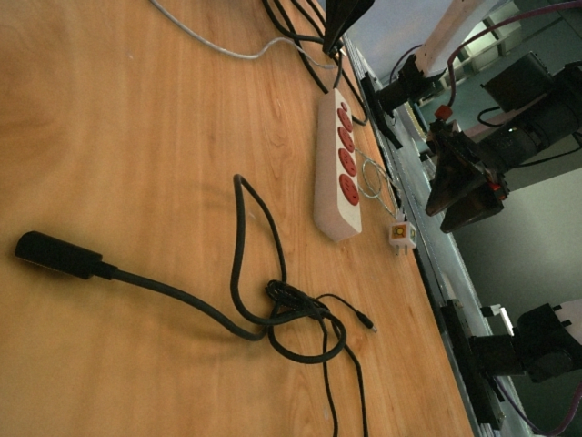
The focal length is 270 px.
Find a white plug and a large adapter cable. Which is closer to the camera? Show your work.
White plug: pixel (404, 233), depth ≈ 40.3 cm
Large adapter cable: pixel (52, 256), depth ≈ 9.4 cm
Depths: 9.4 < 40.3
Closer to the camera: large adapter cable
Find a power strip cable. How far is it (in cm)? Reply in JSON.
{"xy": [295, 36], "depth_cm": 39.3}
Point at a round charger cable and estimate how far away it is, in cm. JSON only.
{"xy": [209, 44], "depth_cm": 23.4}
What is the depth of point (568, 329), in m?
0.378
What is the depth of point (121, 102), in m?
0.151
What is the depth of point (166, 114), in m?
0.173
